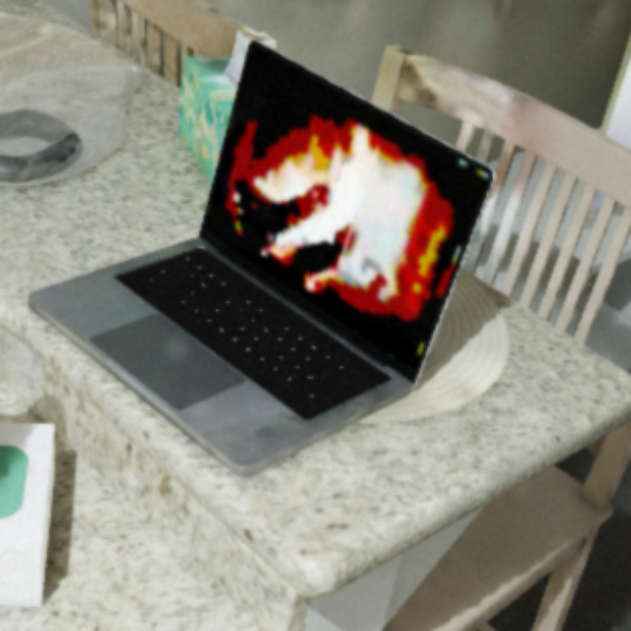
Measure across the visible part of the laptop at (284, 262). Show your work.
Physical size: about 34.3 cm
Endpoints: (162, 415), (402, 118)
Apparent size = sqrt((402 - 162)^2 + (415 - 118)^2) = 382 px
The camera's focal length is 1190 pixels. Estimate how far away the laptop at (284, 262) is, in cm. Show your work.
Depth = focal length * physical size / apparent size = 1190 * 34.3 / 382 = 106.9 cm
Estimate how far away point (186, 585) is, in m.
1.05
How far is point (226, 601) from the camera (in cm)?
104.6
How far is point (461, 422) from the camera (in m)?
1.10
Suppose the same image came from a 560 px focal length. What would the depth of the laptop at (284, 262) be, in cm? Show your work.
Depth = focal length * physical size / apparent size = 560 * 34.3 / 382 = 50.3 cm
